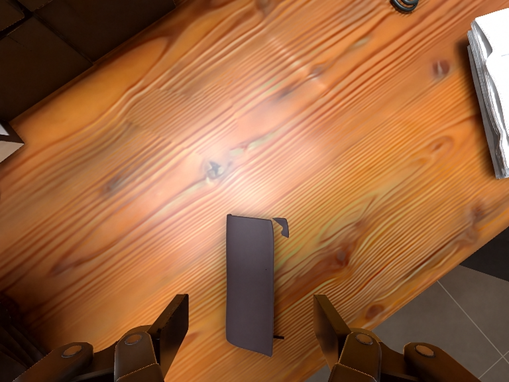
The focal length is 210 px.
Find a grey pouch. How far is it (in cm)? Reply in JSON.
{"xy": [250, 315], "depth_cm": 18.6}
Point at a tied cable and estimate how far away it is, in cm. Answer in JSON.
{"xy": [401, 8], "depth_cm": 20.5}
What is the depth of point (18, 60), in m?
0.164
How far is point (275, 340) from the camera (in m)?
0.202
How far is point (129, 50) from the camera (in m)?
0.206
